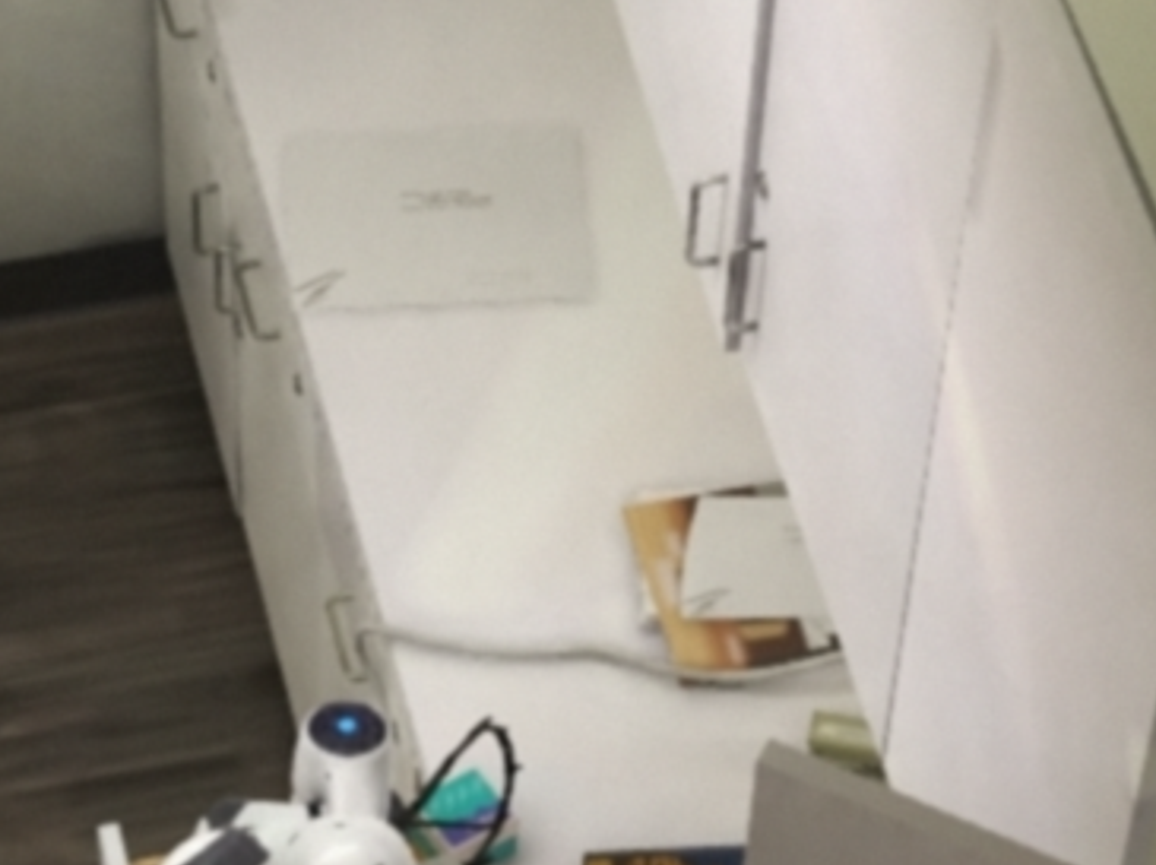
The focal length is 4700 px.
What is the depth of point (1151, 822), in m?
3.067
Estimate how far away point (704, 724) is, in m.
4.374
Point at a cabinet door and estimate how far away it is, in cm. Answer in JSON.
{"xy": [850, 362], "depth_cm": 363.7}
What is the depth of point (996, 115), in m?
3.121
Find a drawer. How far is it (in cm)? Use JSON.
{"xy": [299, 413], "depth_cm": 480.6}
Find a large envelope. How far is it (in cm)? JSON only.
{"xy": [524, 182], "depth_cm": 478.9}
